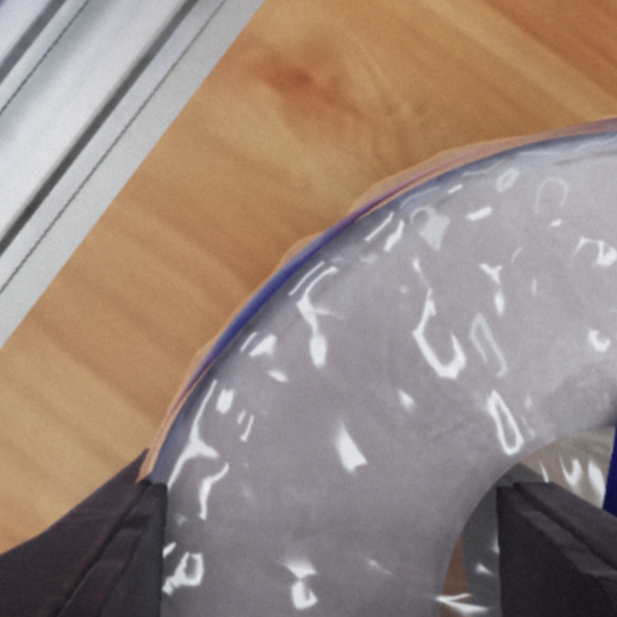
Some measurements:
Could you estimate how far the point at (131,499) is from the camera? In centimetres, please. Digits only. 9.7
Which is closer: the point at (119,321), the point at (109,599)? point at (109,599)
Let me know the depth of the point at (290,26). In centimetres, please. Digits only. 23.2
What depth does the camera see the point at (173,308) at? In centimetres, please. Digits only. 22.5
The point at (502,553) is less than 8 cm from camera, true? Yes or no? No
